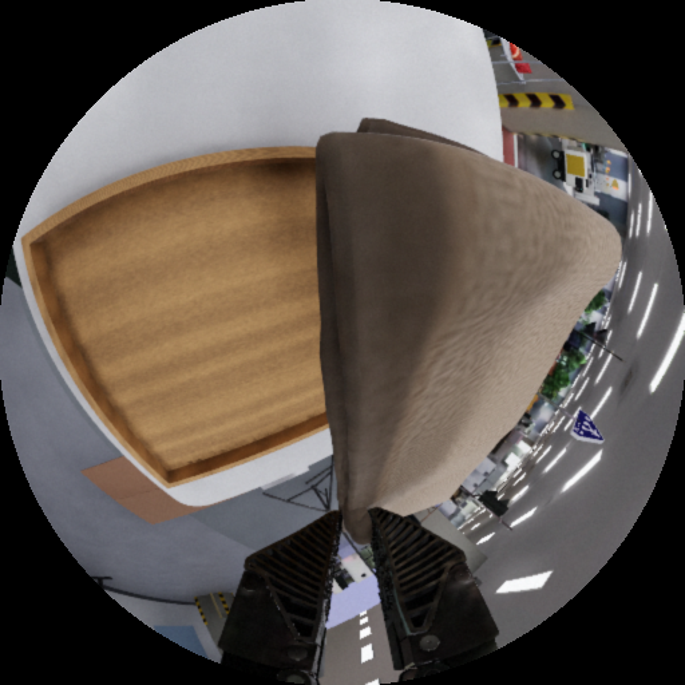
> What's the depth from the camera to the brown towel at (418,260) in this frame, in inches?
It's roughly 0.7 inches from the lens.
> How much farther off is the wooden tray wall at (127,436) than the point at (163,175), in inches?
Roughly 2.1 inches.
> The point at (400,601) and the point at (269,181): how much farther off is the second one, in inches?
Something like 3.7 inches.
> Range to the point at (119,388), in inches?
5.0 inches, roughly.
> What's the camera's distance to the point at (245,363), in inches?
The depth is 7.2 inches.
